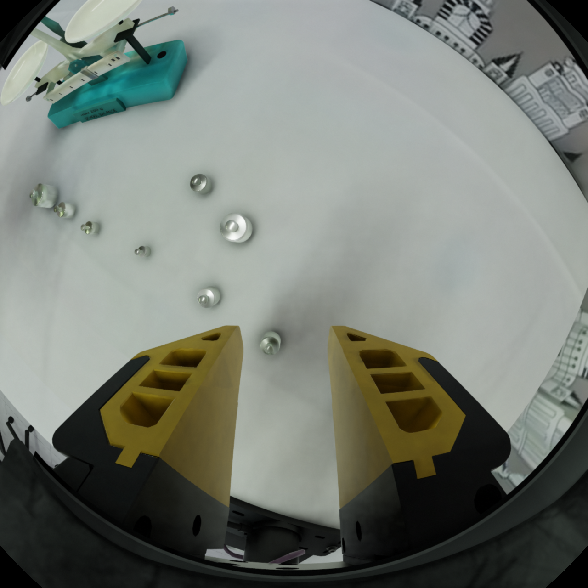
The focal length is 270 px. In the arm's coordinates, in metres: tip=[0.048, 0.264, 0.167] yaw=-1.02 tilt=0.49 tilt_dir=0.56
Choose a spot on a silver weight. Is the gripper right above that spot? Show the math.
Silver weight: pixel (231, 229)
Spot straight below the gripper: (290, 294)
Gap right in the picture ≈ -0.036 m
Gap up in the picture ≈ 0.045 m
Picture right, in the arm's axes = (cos(yaw), sin(yaw)) = (cos(-1.02), sin(-1.02)) = (0.523, -0.852)
Picture up, in the arm's axes = (-sin(yaw), cos(yaw)) = (0.852, 0.523)
Move = gap right * picture right + gap up * picture up = -0.036 * (0.523, -0.852) + 0.045 * (0.852, 0.523) = (0.020, 0.054) m
Goal = tip + move = (0.048, 0.264) + (0.020, 0.054) = (0.068, 0.318) m
Distance to move = sqrt(0.020^2 + 0.054^2) = 0.058 m
Lined up (within 0.02 m)? 0.058 >= 0.02, so no
